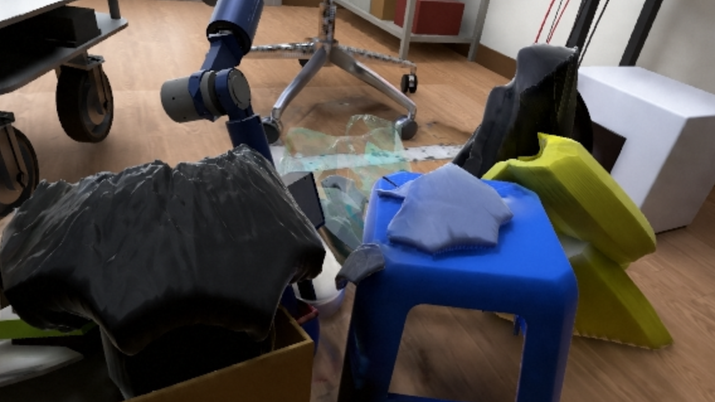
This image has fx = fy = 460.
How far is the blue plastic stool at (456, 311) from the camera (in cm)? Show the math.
Actual span: about 23.6 cm
Edge pixels: (352, 306), (575, 318)
Apparent span = sqrt((575 - 352)^2 + (318 - 306)^2) = 223 px
Depth = focal length * actual span / apparent span = 460 * 23.6 / 223 = 48.7 cm
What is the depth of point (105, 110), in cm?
106.6
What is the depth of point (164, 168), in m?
0.35
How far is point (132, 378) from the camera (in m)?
0.33
